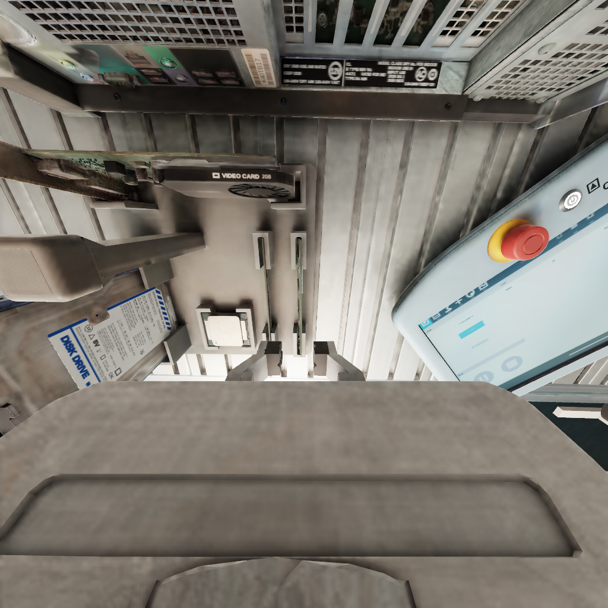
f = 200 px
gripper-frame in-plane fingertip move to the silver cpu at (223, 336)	left: 9 cm / down: 5 cm
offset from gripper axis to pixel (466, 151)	right: 16 cm / up: 14 cm
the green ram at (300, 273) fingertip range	8 cm
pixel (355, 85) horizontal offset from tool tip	right: 5 cm
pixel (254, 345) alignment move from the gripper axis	left: 6 cm / down: 6 cm
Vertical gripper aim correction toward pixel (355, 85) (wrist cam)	up
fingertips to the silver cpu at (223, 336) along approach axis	9 cm
